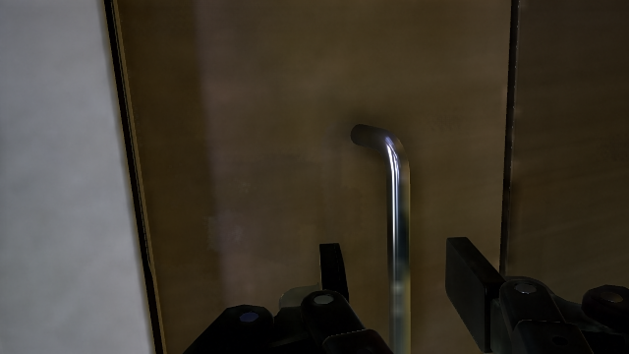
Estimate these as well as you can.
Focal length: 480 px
Between the spot at pixel (x=114, y=111) and the spot at pixel (x=262, y=193), the nearer to the camera turns out to be the spot at pixel (x=114, y=111).
The segment joining the spot at pixel (x=3, y=93) and the spot at pixel (x=114, y=111) has a length of 2.3 cm.
From the lens, the spot at pixel (x=3, y=93) is about 10.7 cm away.
Measured in 3D, the distance from the spot at pixel (x=427, y=265) to the spot at pixel (x=65, y=148) is 15.1 cm.
